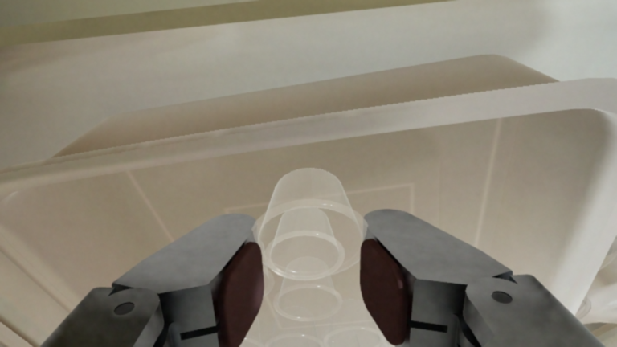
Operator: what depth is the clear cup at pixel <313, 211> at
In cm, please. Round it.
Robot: 18
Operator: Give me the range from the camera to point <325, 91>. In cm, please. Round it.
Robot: 16
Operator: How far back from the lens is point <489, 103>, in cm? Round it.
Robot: 12
